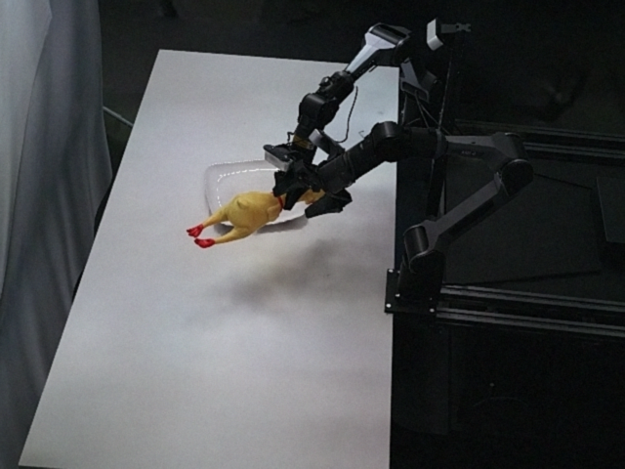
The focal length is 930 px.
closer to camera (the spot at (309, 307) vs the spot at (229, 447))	The spot at (229, 447)
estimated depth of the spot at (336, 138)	2.45 metres
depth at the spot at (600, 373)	2.34 metres
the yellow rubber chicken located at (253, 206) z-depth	1.97 metres
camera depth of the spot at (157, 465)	1.72 metres
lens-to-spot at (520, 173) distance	1.76 metres
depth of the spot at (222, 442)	1.76 metres
